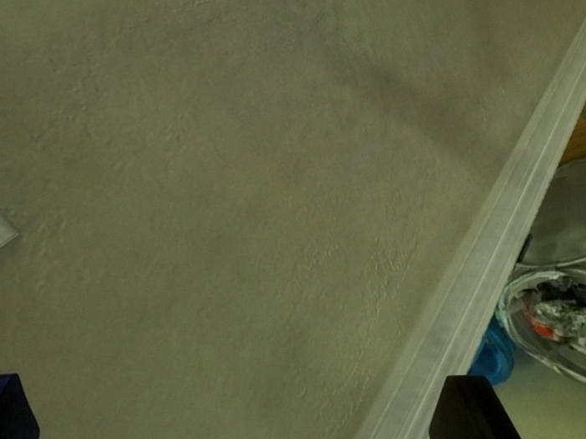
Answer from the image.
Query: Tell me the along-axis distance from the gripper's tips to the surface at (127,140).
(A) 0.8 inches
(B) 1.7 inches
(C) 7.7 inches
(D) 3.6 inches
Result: C
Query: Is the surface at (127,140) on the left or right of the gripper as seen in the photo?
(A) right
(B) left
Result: B
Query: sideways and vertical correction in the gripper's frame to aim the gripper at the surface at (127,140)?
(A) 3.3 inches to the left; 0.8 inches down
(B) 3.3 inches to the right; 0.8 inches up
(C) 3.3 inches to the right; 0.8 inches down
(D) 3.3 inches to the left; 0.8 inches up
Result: A
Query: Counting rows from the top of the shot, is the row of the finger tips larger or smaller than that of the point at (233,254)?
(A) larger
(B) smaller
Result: A
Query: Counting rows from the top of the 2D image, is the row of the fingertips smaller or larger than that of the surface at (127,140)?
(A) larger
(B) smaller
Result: A
